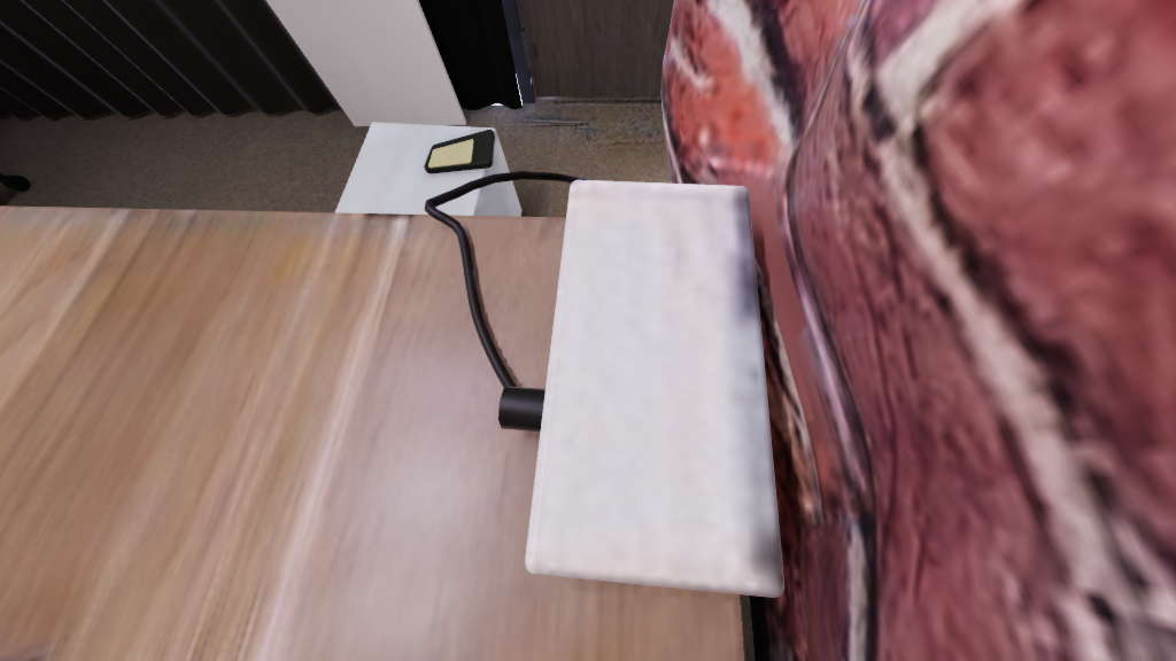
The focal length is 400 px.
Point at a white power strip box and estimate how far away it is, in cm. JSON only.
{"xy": [665, 418], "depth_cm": 12.5}
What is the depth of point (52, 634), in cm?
15.3
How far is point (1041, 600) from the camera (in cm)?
6.7
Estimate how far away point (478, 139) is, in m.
0.97
